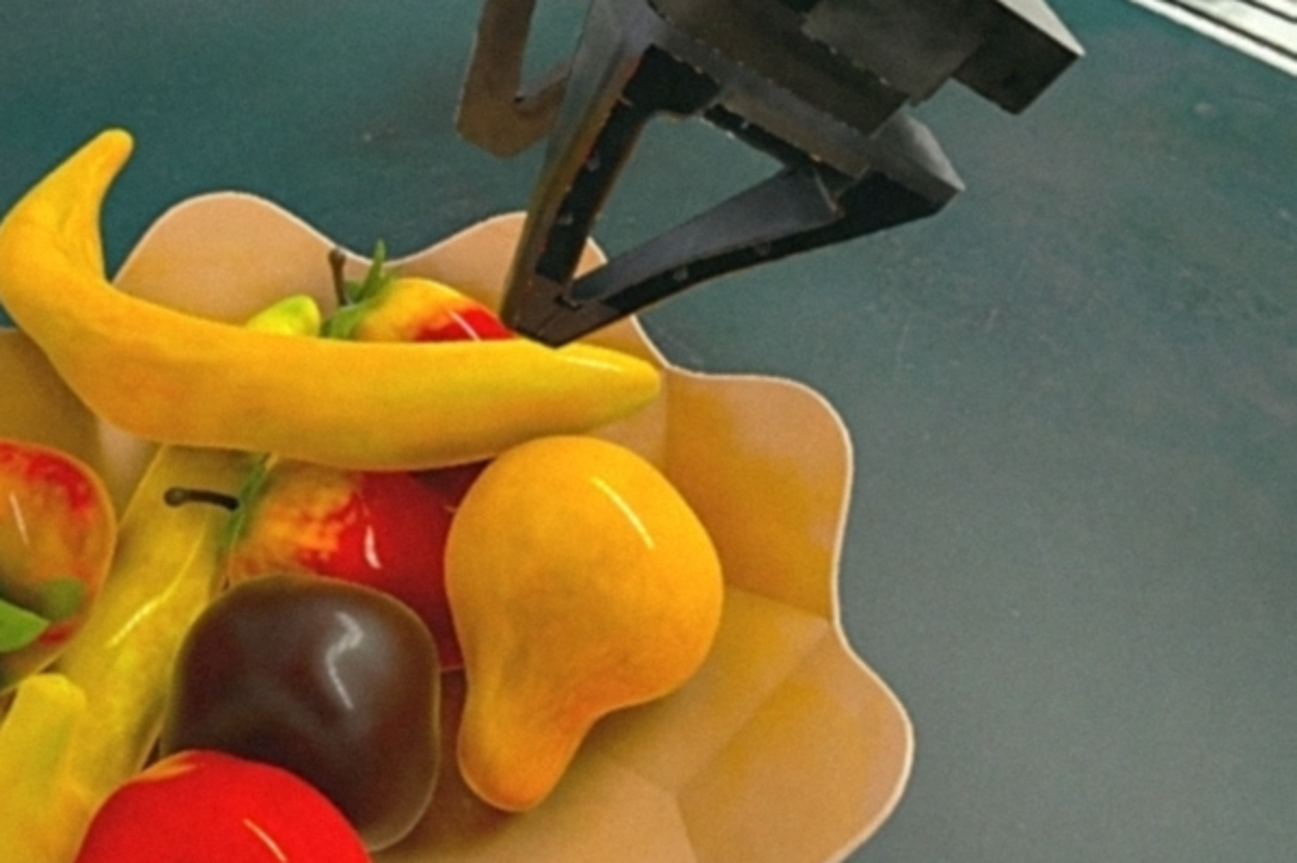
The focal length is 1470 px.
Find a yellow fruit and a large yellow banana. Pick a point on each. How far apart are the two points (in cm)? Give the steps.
Yellow fruit: pixel (562, 518), depth ≈ 31.4 cm
Large yellow banana: pixel (348, 404), depth ≈ 33.8 cm
Offset in the image plane ≈ 5.3 cm
Depth offset = 33.8 - 31.4 = 2.4 cm
Distance = sqrt(offset in the image plane^2 + depth offset^2) = sqrt(5.3^2 + 2.4^2) = 5.8 cm
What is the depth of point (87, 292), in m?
0.364
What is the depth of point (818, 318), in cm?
49.4
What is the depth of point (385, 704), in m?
0.303
